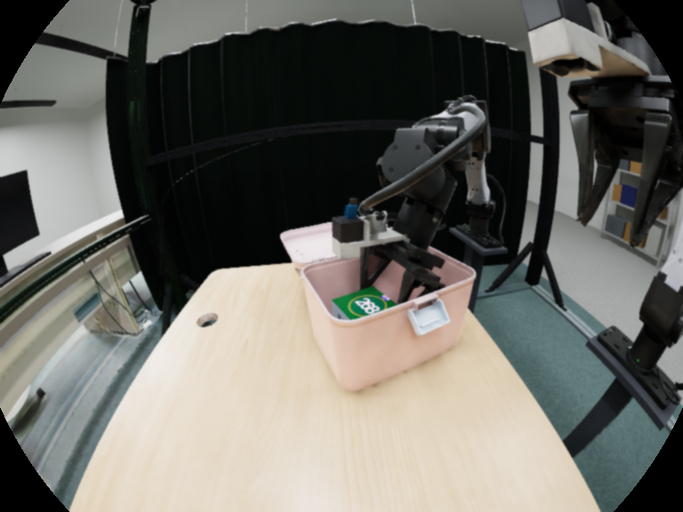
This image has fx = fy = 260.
Q: I want to know how far the surface at x=188, y=348 is from the camera. [inches] Round it. Tell me briefly.
A: About 15 inches from the camera.
Q: Could you estimate how far the surface at x=373, y=420 is from the camera? [inches] Round it. Tell me briefly.
A: That's 10 inches.
Q: What's the z-distance of the surface at x=354, y=134 from the camera? [inches] Round it. Tell me briefly.
A: Somewhere near 56 inches.
Q: The surface at x=233, y=316 — depth? [inches] Round it. Tell me briefly.
A: Depth: 19 inches.
Q: is the surface at x=395, y=316 further away than 5.9 inches from cam
True or false?
A: true
